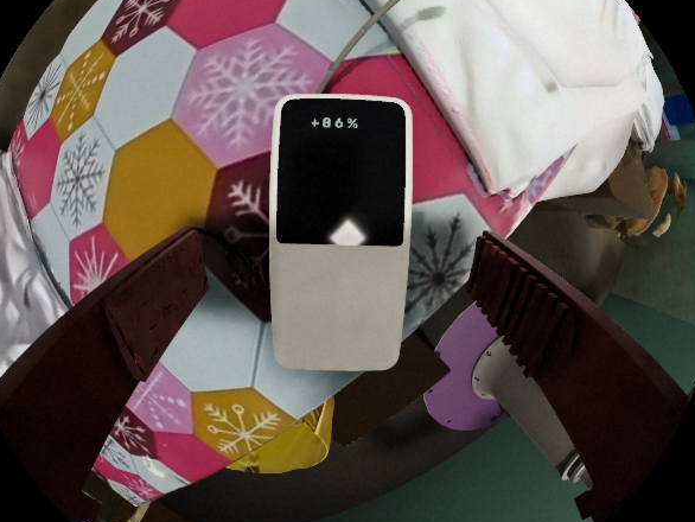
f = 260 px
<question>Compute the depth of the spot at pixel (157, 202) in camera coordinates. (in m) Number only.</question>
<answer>0.139</answer>
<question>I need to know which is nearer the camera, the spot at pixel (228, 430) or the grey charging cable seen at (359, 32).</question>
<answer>grey charging cable seen at (359, 32)</answer>
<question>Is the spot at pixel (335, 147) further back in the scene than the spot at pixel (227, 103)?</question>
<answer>no</answer>
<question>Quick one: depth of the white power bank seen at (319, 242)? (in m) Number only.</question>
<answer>0.118</answer>
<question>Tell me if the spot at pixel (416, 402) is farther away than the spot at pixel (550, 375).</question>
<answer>yes</answer>
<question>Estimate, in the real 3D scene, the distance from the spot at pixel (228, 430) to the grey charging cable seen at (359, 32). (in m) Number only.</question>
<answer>0.281</answer>
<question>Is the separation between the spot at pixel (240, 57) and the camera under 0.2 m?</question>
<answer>yes</answer>
